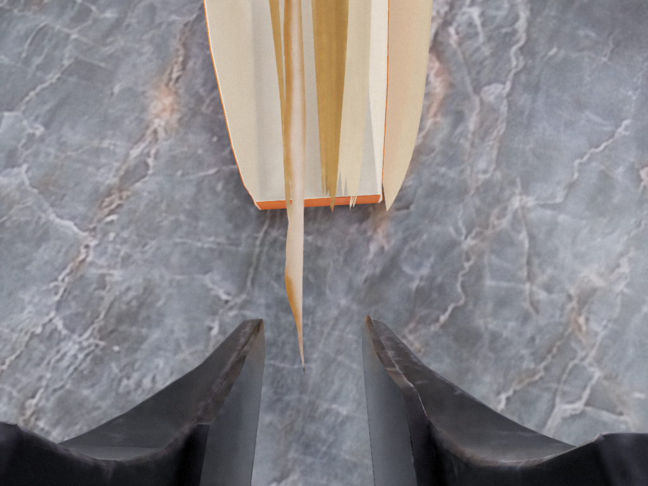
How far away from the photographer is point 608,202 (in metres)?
0.226

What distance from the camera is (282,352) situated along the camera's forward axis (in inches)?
8.41

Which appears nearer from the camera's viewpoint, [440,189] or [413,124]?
[413,124]

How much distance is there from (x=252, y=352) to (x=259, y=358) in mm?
16

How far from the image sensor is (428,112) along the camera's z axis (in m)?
0.232

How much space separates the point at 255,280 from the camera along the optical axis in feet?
0.717

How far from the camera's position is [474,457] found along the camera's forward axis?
6.1 cm

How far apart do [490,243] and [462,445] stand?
0.536ft

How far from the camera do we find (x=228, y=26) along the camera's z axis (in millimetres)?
180

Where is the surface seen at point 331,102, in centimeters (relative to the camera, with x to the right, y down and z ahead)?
(0.2, -4.3, 16.9)

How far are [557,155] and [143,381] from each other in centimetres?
18.7

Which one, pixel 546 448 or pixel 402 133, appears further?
pixel 402 133

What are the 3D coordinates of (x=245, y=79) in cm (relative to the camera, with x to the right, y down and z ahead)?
(-2.9, -6.1, 20.8)

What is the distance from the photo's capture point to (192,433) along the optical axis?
7.8cm

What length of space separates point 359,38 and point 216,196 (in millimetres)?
96

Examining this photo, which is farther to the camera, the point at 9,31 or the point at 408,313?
the point at 9,31

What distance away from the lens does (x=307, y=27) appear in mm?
236

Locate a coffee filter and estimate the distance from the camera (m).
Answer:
(297, 145), 0.139 m
